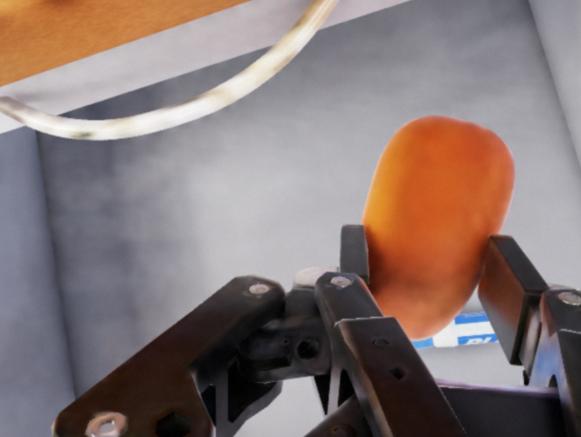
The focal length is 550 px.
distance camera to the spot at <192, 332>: 10.4 centimeters
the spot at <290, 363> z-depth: 12.4 centimeters
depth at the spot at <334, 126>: 33.9 centimeters
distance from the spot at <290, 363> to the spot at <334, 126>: 23.4 centimeters
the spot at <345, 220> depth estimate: 33.1 centimeters
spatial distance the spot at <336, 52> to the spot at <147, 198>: 15.5 centimeters
